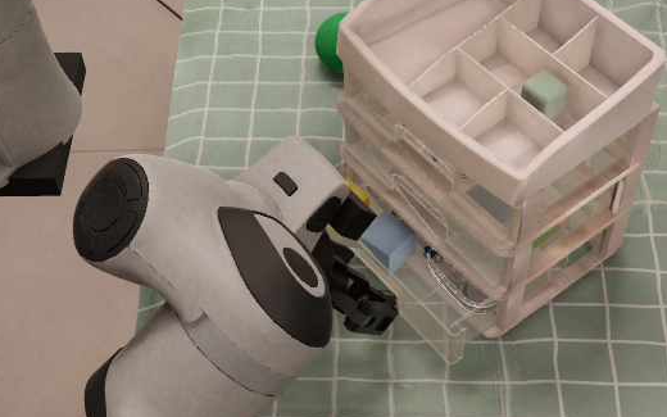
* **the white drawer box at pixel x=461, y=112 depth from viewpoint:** 886 millimeters
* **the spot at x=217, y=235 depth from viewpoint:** 709 millimeters
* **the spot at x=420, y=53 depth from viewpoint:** 928 millimeters
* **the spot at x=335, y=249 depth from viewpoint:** 990 millimeters
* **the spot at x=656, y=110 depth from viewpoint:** 887 millimeters
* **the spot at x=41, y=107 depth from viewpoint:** 1071 millimeters
